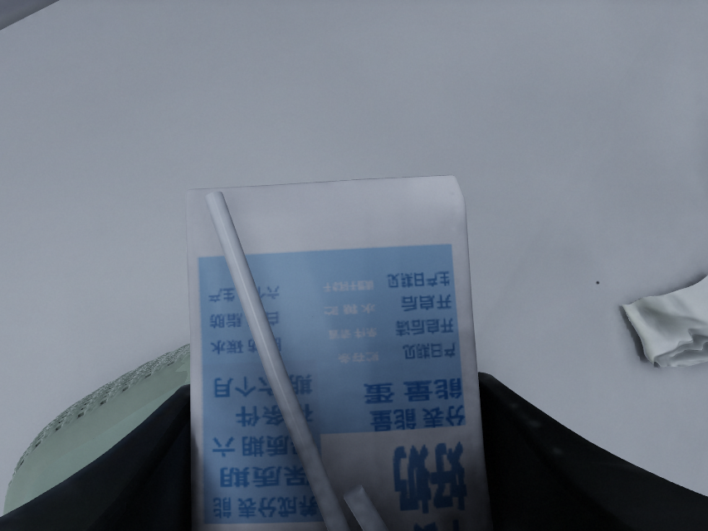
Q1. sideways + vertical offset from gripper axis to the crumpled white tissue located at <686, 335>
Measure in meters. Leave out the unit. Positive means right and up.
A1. [0.218, -0.057]

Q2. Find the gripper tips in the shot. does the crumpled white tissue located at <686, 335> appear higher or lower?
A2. higher

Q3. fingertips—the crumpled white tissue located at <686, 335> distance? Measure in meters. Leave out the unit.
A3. 0.274

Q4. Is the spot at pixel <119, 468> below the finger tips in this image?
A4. yes

